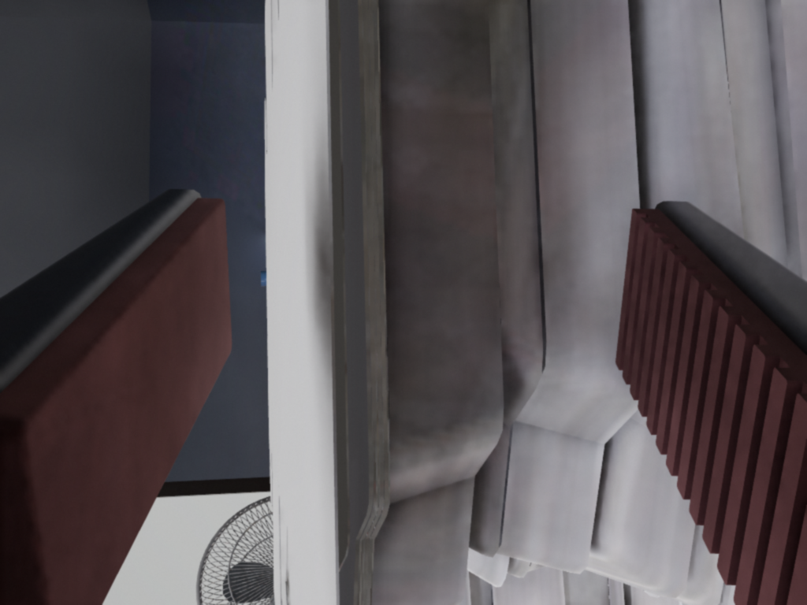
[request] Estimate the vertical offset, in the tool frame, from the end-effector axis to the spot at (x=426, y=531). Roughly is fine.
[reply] down by 6 cm
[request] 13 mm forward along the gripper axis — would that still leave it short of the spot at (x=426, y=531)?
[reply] yes
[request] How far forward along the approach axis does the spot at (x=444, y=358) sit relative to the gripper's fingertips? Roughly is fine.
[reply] 2 cm
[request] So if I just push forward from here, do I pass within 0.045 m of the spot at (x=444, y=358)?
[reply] yes
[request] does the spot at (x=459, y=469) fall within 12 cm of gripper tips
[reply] yes
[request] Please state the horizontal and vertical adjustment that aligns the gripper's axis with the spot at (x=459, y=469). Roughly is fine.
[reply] right by 1 cm, down by 4 cm
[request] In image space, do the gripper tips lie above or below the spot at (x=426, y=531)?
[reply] above
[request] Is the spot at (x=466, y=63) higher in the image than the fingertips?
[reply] yes
